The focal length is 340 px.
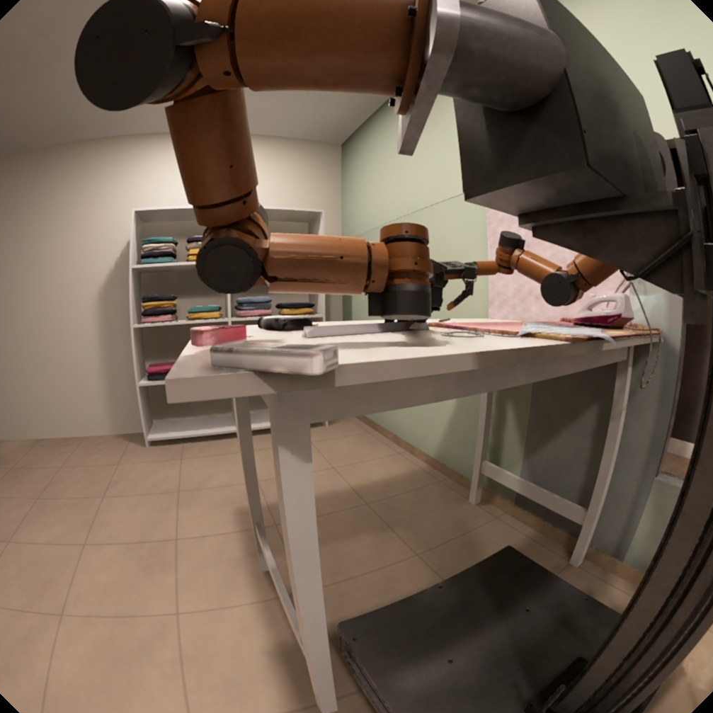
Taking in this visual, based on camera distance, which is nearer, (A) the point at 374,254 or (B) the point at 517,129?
(B) the point at 517,129

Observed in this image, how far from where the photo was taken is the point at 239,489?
1840 mm

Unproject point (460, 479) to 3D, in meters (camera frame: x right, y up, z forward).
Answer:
(0.628, -0.743, 1.878)

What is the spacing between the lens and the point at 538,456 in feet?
4.487

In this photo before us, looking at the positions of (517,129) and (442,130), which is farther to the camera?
(442,130)

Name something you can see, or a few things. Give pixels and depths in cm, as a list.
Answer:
- grey ruler [374, 329]: 70.8 cm
- blue-grey cloth [525, 324]: 91.2 cm

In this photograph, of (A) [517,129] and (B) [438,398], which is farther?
(B) [438,398]

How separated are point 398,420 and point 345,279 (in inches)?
85.41

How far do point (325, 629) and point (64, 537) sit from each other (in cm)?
159.3

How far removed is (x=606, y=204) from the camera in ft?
0.836

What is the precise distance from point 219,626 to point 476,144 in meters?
1.436

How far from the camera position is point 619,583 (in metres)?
0.861

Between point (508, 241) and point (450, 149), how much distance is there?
109.4 cm

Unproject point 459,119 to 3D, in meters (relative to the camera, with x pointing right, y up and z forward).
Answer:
(0.121, 0.278, 0.315)

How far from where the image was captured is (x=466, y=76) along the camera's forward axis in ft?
0.694

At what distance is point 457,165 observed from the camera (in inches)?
65.47

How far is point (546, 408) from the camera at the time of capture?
1.330 meters

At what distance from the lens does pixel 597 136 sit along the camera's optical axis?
0.202 m
